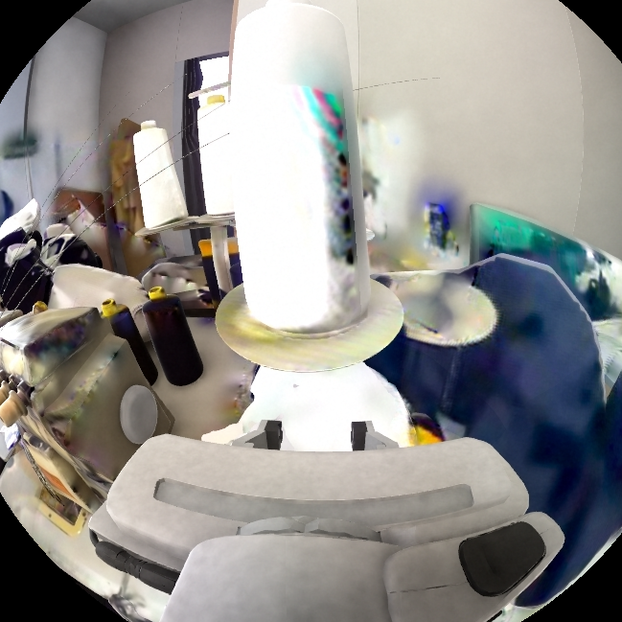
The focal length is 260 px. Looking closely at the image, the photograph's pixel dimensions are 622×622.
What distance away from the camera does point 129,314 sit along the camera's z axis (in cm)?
39.1

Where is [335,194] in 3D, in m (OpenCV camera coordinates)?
(0.011, -0.055, 0.114)

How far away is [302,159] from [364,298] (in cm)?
8.6

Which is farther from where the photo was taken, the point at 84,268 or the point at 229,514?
the point at 84,268

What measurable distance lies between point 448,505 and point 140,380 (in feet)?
1.14

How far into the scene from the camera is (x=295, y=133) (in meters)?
0.10

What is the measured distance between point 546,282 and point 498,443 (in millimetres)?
284

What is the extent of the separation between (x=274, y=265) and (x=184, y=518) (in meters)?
0.12

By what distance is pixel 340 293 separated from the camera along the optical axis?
0.14 m

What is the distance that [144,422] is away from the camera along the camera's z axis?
26.2 centimetres

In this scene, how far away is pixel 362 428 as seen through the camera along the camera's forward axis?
0.16m

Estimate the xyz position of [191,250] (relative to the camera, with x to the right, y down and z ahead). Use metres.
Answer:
(-0.888, -0.434, 1.752)

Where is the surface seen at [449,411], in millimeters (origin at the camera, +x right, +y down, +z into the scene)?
(185, 138, 299)

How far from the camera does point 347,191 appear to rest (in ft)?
0.39

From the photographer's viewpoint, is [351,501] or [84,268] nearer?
[351,501]

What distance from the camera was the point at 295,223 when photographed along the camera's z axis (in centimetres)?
11.5

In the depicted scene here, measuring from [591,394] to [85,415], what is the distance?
57.8cm

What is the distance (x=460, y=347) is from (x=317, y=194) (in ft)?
1.06

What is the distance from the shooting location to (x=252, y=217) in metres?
0.12

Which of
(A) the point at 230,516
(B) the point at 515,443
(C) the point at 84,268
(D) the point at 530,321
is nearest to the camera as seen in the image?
(A) the point at 230,516

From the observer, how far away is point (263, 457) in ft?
0.39

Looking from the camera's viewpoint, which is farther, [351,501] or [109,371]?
[109,371]

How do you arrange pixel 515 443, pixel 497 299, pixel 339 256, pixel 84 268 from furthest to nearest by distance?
1. pixel 84 268
2. pixel 497 299
3. pixel 515 443
4. pixel 339 256
